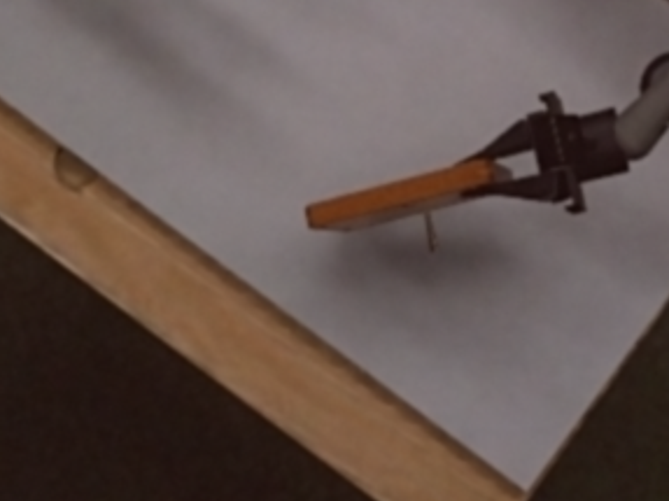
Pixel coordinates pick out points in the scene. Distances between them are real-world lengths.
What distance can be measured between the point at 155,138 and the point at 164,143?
0.034 feet

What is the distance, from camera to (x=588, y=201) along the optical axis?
130.9cm

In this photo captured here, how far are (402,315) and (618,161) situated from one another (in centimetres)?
28.5

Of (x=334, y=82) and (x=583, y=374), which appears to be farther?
(x=334, y=82)

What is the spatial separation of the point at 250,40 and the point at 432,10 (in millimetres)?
188

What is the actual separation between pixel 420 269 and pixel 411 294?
0.027 meters

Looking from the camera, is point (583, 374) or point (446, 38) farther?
point (446, 38)

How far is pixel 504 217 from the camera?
51.41 inches

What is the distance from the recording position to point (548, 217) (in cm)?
130.5

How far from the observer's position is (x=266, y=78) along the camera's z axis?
4.421 ft

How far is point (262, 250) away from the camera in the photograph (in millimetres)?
1300

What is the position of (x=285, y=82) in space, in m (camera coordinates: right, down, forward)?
(-0.049, -0.168, 1.346)

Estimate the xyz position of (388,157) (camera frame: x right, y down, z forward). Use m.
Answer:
(0.054, -0.093, 1.324)

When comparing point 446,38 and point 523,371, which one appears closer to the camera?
point 523,371

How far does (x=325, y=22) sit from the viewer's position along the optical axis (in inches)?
53.66

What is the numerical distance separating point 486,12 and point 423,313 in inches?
12.72

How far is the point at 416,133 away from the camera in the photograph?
4.363 ft

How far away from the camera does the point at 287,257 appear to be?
1.298 meters

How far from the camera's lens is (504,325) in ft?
4.190

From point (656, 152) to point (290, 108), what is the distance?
370 millimetres

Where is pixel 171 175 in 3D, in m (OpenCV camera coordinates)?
(-0.160, -0.073, 1.321)
